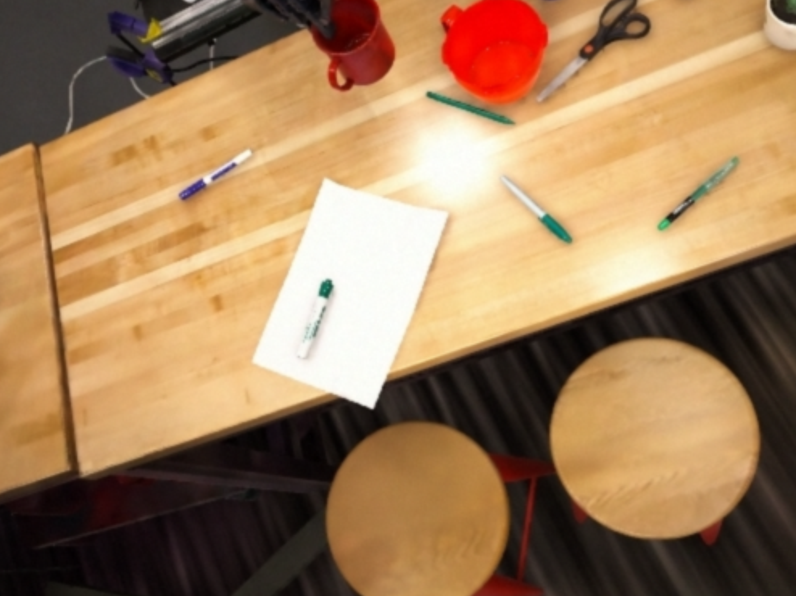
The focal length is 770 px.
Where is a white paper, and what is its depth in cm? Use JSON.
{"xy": [355, 322], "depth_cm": 109.2}
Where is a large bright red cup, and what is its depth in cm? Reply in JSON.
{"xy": [480, 52], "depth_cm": 112.8}
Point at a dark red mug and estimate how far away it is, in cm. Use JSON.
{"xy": [361, 24], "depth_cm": 100.6}
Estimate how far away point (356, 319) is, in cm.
109.2
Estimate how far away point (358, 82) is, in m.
0.999
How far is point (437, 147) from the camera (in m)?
1.120
